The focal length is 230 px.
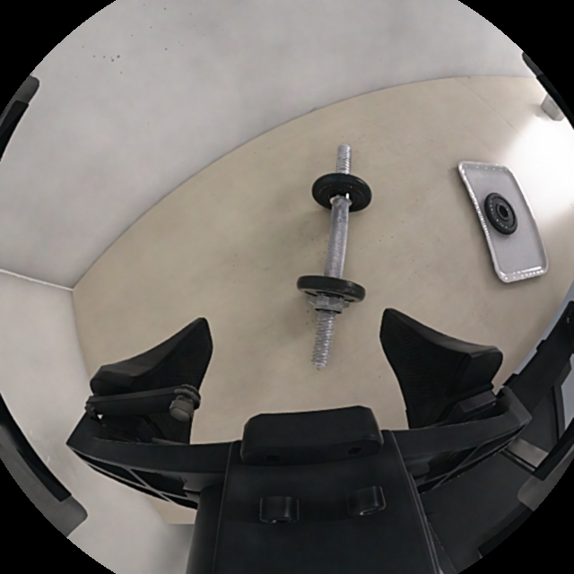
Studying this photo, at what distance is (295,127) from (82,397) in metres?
0.810

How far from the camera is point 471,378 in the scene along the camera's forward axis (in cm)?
5.7

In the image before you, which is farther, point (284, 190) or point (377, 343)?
point (284, 190)

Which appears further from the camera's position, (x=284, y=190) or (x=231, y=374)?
(x=284, y=190)

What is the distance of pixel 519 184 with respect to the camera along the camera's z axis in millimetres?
310

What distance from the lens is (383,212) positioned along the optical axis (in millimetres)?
357

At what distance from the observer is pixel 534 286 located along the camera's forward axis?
0.274 meters

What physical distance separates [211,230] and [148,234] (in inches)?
6.61

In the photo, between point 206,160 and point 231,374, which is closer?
point 231,374

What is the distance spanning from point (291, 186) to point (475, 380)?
0.405 m

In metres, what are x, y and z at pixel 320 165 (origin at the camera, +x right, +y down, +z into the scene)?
(0.064, -0.232, 0.394)

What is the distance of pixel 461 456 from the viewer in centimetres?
4.0

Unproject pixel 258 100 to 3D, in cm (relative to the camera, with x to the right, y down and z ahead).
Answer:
(-5.6, -36.9, 35.0)

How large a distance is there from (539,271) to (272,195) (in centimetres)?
57.7

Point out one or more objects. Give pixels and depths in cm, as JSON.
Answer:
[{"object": "white tray", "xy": [508, 260], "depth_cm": 29.3}, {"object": "silver dumbbell bar", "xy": [334, 237], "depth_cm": 30.3}, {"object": "silver collar nut", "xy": [329, 300], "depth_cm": 28.1}, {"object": "black plate", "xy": [354, 291], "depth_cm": 26.0}]

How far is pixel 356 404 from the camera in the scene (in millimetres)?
310

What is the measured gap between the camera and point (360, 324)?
1.089 ft

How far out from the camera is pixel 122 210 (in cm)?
40.2
